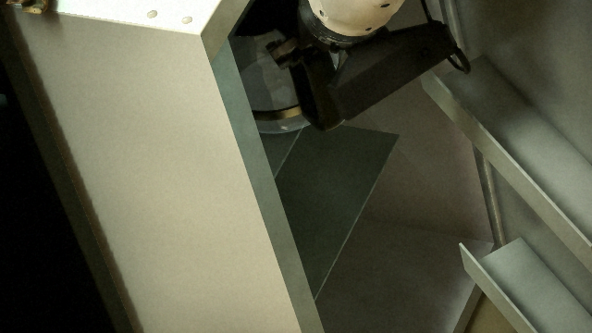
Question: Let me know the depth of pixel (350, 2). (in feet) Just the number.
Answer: 6.4

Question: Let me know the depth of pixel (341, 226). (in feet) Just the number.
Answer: 8.5

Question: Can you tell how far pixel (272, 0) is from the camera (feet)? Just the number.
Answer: 7.6

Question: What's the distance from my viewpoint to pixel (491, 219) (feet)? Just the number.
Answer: 9.0

